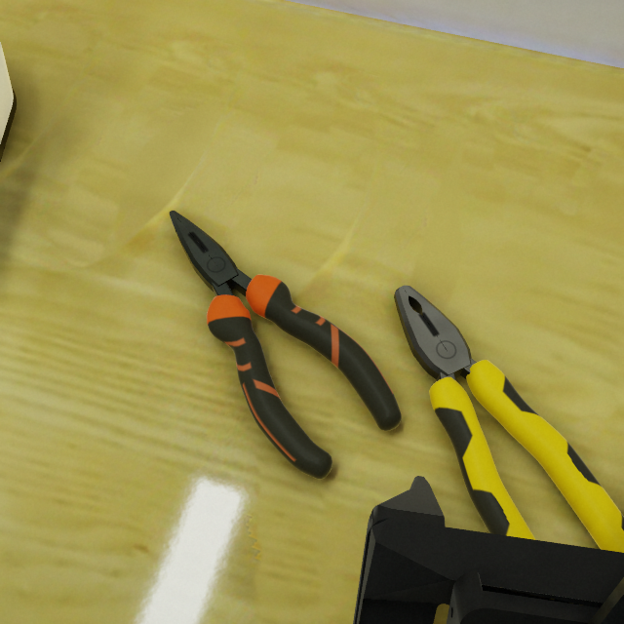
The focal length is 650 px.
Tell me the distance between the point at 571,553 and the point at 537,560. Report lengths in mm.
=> ~10 millimetres
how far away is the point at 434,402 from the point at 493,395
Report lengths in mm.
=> ~27 millimetres
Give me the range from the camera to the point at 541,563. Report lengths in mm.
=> ~165 millimetres
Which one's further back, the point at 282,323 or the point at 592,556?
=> The point at 282,323
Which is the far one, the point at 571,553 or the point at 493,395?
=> The point at 493,395
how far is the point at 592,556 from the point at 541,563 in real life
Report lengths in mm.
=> ~14 millimetres
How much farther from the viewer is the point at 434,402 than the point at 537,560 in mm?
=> ~130 millimetres
